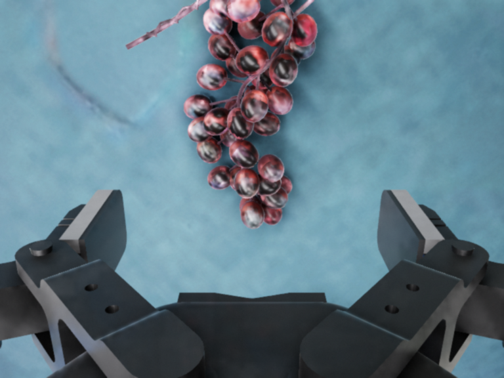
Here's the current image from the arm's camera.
- How far must I translate sideways so my jaws align with pixel (453, 133) in cm? Reply in plain English.
- Just about 13.5 centimetres right.
- How far are the fingers' ends from pixel (140, 2) in cm? Reply in plain English.
- roughly 18.3 centimetres
- Tell me the sideways offset of pixel (8, 182) relative to the end effector. Give it in cm. Reply in plain English.
- Looks like 16.9 centimetres left.
- Is pixel (8, 182) still farther away than 10 centimetres along the line the tool tip is pointing? Answer yes or no.
- Yes.
- Teleop check — nudging the hand 30 centimetres forward, would it still be short of pixel (453, 133)? Answer yes or no.
- No.
